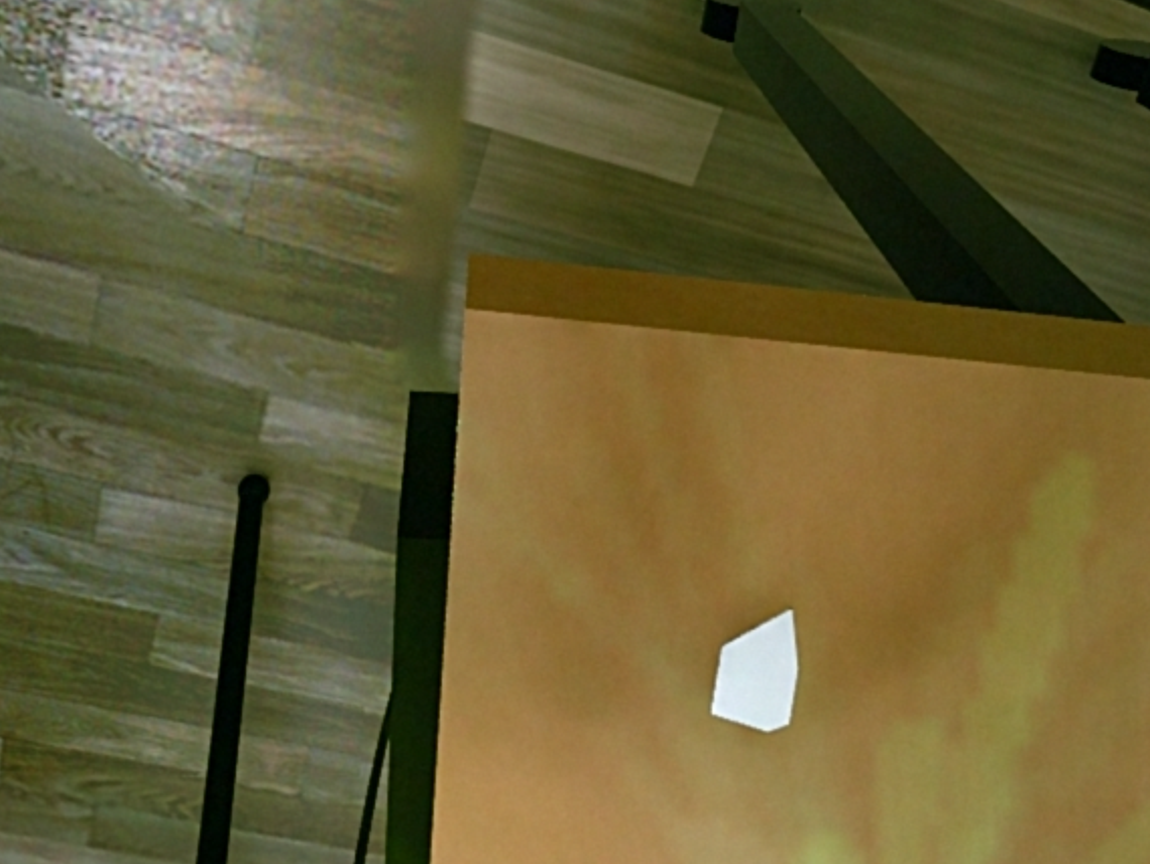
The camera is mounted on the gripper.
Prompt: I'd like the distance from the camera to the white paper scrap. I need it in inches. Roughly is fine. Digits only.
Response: 7

